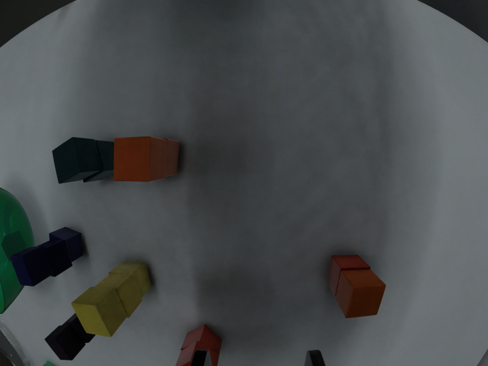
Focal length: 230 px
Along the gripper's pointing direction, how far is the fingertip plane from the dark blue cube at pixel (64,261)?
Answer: 0.049 metres
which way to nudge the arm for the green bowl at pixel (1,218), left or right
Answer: left
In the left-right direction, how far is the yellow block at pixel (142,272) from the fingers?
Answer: 0.097 metres to the left
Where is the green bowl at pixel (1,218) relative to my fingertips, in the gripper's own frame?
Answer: 0.240 metres to the left, 0.065 metres up and 0.027 metres forward
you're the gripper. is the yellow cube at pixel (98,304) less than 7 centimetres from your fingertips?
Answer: no
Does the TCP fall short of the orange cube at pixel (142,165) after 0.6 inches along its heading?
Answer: yes
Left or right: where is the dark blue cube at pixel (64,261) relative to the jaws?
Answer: left
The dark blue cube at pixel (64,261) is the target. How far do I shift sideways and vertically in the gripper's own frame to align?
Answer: 0.168 metres to the left and 0.024 metres up
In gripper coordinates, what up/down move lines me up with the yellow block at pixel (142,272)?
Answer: 0.012 metres up
